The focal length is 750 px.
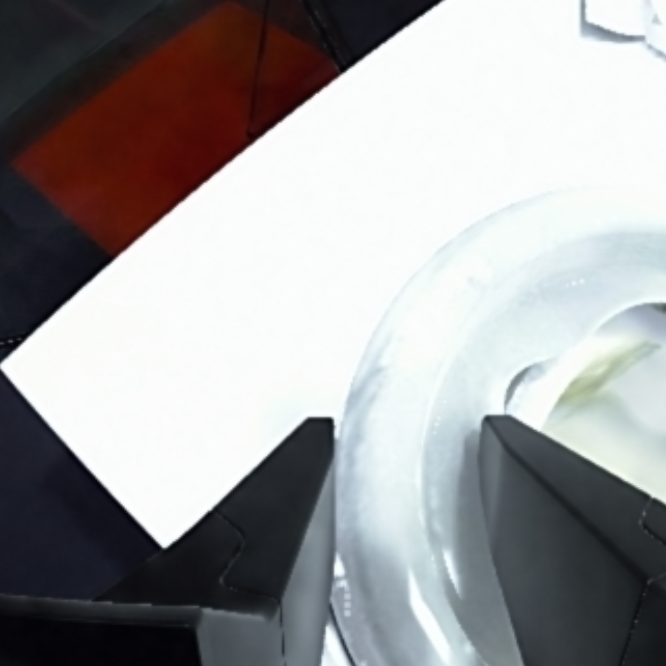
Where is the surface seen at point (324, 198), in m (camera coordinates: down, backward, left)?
(-0.079, -0.432, 0.005)

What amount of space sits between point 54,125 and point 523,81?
3.896ft

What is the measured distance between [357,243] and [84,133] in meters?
1.150

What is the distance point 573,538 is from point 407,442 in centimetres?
2.9

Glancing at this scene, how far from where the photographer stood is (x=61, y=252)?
1.273m

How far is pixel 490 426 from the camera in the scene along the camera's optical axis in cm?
10.2

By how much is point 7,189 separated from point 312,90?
63.1 cm

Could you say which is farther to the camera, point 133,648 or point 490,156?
point 490,156

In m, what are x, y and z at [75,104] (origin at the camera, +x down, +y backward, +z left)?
(-0.472, -1.427, 0.530)

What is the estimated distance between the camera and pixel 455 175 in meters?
0.439

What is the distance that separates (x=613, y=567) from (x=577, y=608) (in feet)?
0.034

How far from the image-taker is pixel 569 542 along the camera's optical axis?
74 mm

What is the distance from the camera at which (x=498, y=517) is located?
3.78 inches

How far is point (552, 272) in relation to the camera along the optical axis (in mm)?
120

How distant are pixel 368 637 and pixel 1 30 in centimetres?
182.2

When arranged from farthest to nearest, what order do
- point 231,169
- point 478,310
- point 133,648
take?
point 231,169
point 478,310
point 133,648

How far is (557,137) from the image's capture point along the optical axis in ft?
1.485

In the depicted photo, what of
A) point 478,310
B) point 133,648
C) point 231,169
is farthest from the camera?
point 231,169

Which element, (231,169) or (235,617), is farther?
(231,169)

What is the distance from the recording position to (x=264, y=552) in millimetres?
66

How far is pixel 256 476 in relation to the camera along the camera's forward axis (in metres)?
0.084

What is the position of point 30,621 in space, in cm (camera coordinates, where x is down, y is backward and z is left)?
(1.5, -3.4, 1.6)
